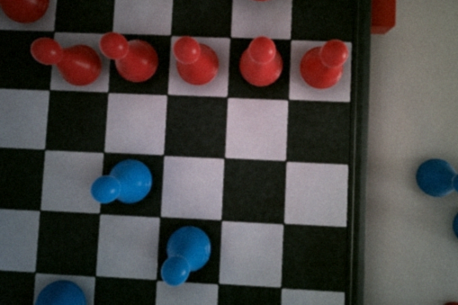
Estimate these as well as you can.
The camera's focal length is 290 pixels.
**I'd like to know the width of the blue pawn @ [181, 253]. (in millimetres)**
13 millimetres

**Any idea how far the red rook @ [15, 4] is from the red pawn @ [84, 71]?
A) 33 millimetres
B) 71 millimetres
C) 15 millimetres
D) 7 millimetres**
A)

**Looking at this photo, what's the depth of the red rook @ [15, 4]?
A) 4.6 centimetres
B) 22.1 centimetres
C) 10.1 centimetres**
C)

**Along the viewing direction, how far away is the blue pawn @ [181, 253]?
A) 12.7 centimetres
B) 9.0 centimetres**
B)

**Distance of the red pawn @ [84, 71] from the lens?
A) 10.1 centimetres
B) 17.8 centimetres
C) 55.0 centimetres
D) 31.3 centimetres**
A)

